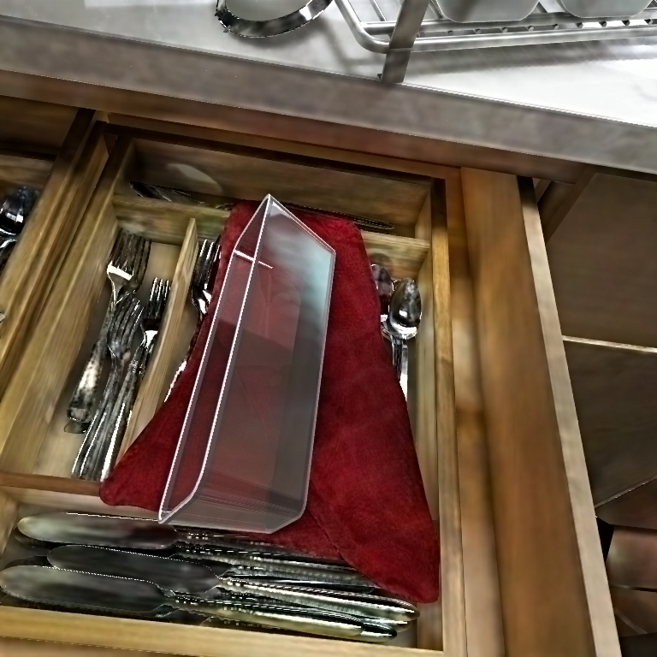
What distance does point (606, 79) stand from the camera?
1.219 feet

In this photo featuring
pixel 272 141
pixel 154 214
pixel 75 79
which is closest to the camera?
pixel 75 79

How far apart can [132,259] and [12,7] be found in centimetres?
19.6

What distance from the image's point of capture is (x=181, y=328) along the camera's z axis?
446mm

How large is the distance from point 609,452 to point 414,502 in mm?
596

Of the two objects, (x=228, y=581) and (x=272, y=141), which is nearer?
(x=228, y=581)

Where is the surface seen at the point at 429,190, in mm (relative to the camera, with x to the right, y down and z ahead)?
(91, -123, 495)

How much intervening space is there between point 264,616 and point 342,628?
0.046 meters

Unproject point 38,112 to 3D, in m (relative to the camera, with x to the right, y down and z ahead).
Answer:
(-0.257, -0.191, 0.490)

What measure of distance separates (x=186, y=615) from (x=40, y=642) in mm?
88

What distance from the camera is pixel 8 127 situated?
50.5 centimetres

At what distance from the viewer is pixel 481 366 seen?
0.472m

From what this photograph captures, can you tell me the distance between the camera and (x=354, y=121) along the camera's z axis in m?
0.363

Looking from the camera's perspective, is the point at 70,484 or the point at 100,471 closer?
the point at 70,484

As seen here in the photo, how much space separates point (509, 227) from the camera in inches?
17.60

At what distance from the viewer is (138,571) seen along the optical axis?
333mm

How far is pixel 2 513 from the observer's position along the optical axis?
0.337 m
